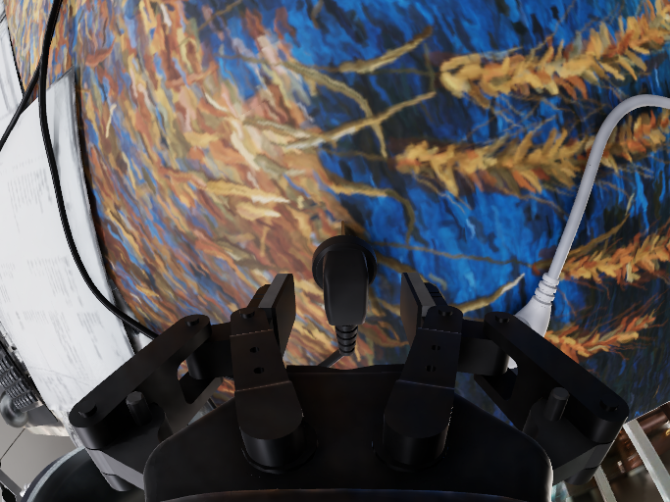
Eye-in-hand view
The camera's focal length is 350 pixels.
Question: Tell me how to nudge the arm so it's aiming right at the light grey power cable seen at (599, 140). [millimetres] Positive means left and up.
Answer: [-137, +78]

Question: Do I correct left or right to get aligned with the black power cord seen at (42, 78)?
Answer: left

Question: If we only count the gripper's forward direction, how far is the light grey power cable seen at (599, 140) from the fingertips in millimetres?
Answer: 20

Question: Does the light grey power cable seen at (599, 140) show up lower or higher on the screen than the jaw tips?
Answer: higher

